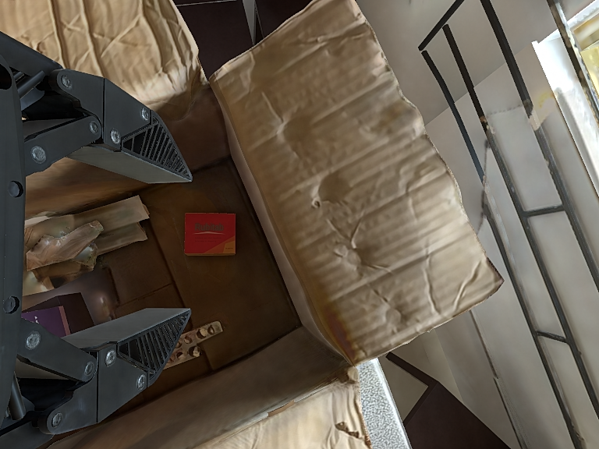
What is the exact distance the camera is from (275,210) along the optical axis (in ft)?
0.878

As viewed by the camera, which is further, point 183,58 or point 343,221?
point 183,58

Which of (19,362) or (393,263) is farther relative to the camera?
(393,263)

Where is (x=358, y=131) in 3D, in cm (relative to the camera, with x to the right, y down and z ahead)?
(4.5, -7.1, 25.3)

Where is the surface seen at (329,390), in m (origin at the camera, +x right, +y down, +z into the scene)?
(0.024, 0.130, 0.262)

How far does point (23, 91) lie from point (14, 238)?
50 mm

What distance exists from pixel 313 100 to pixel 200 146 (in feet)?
0.676

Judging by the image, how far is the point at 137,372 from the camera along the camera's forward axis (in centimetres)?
13.5

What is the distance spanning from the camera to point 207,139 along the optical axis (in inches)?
15.76

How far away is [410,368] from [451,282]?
1.267m

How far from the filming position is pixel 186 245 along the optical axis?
43.8 cm

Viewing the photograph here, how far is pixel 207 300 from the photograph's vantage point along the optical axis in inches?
18.36

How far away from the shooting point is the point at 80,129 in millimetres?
107

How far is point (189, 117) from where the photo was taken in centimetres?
31.5

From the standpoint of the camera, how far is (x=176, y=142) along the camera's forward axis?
366mm

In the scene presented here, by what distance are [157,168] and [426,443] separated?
1348mm
